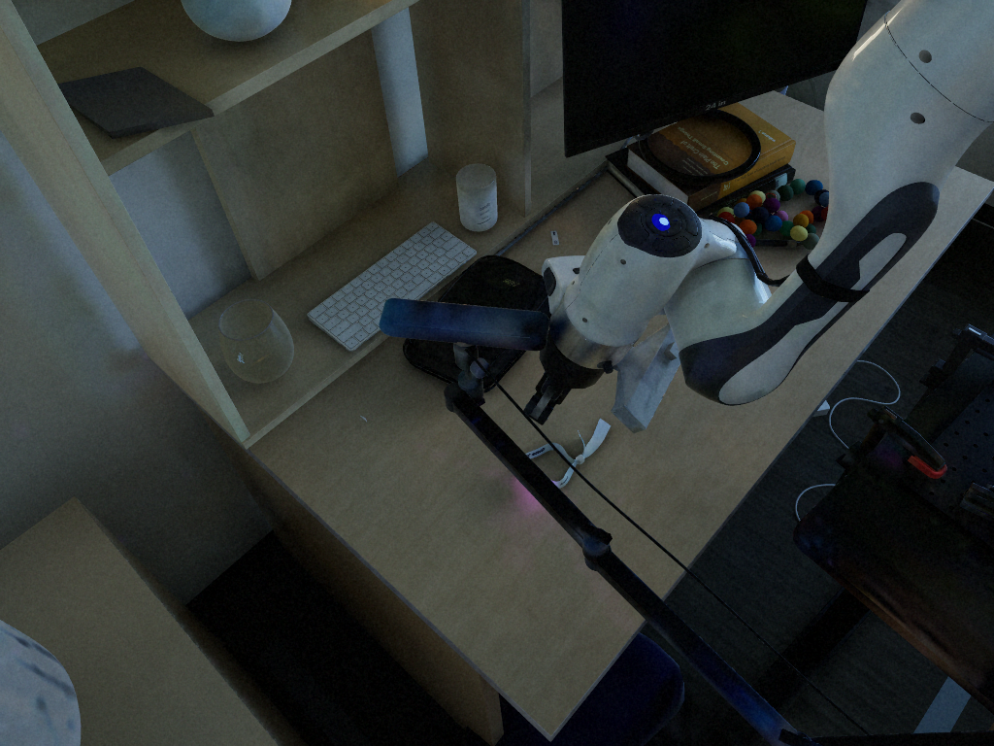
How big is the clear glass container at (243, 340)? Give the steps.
Real span: about 12.0 cm
Endpoints: (235, 302), (274, 379)
Apparent span = sqrt((274 - 235)^2 + (379 - 302)^2) = 86 px
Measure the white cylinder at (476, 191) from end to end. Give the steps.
Real span: about 10.8 cm
Endpoints: (476, 164), (476, 230)
Apparent span = 230 - 164 = 66 px
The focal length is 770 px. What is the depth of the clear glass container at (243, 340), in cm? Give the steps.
Distance = focal length * real span / apparent span = 770 * 12.0 / 86 = 107.4 cm
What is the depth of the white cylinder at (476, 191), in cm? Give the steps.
Distance = focal length * real span / apparent span = 770 * 10.8 / 66 = 126.0 cm
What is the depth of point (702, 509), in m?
1.01
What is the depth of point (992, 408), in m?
1.01
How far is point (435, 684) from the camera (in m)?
1.42
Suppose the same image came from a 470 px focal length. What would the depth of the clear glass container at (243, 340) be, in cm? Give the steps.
Distance = focal length * real span / apparent span = 470 * 12.0 / 86 = 65.6 cm
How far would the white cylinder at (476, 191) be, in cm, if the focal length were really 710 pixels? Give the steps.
Distance = focal length * real span / apparent span = 710 * 10.8 / 66 = 116.2 cm
